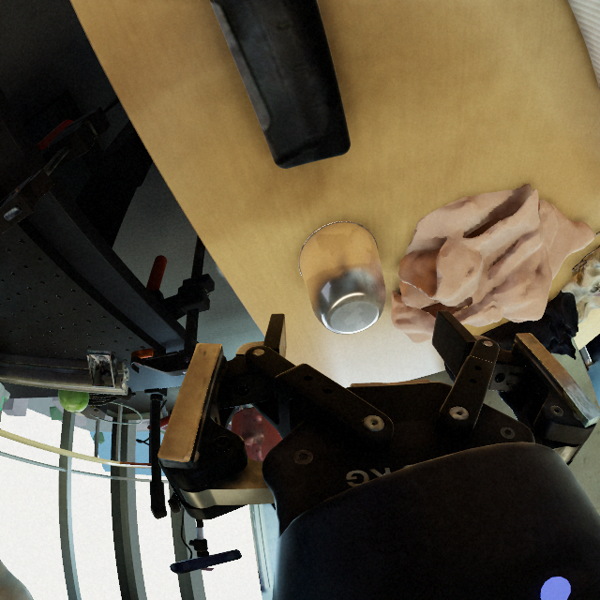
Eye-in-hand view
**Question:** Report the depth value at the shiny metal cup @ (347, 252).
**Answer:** 22 cm

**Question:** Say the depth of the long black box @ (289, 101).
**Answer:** 12 cm

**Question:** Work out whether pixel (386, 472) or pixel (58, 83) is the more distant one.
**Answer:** pixel (58, 83)

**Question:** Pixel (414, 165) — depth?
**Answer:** 19 cm

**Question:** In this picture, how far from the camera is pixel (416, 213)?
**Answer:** 23 cm

